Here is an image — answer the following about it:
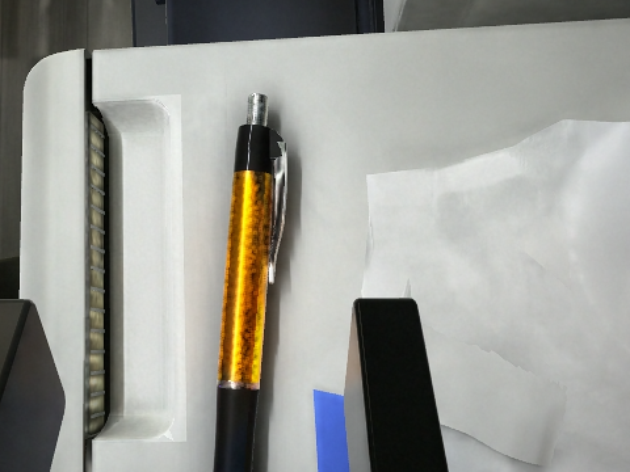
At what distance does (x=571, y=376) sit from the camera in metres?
0.22

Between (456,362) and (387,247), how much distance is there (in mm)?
38

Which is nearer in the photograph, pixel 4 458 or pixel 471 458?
pixel 4 458

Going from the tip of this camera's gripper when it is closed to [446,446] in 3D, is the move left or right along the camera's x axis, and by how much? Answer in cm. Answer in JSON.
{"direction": "right", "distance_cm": 5.2}

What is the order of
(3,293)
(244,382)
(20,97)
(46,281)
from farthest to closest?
(20,97), (3,293), (46,281), (244,382)

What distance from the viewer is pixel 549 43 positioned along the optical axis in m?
0.23

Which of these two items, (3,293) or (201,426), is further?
(3,293)

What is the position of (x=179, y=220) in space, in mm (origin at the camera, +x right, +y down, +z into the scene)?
(-42, -5, 227)

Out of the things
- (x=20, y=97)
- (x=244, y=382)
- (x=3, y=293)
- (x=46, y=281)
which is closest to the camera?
(x=244, y=382)

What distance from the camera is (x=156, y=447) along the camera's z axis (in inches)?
8.55

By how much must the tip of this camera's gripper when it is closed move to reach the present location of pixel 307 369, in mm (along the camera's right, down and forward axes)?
(12, 25, 126)

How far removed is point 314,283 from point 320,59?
0.07m

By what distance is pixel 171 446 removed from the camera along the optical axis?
0.712 feet

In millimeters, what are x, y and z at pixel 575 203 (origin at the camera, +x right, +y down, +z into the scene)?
(76, -9, 223)

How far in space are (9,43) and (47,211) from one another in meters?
1.19

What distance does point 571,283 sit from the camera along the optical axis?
0.722 ft

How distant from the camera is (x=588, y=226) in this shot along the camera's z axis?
22.3 cm

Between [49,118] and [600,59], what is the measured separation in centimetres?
17.3

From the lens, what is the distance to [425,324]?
0.702 feet

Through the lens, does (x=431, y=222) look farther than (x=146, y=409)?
No

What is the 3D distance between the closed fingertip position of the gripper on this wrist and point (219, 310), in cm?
13.0

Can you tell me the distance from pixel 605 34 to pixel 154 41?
34.1 centimetres

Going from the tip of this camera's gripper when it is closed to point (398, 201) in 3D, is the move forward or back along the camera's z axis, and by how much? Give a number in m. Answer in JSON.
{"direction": "forward", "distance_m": 0.119}

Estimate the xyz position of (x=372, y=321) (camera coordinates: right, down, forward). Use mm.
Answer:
(6, 9, 82)

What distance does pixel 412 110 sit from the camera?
0.756 ft

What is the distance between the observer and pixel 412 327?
0.269ft

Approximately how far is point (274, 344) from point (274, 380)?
0.035 ft
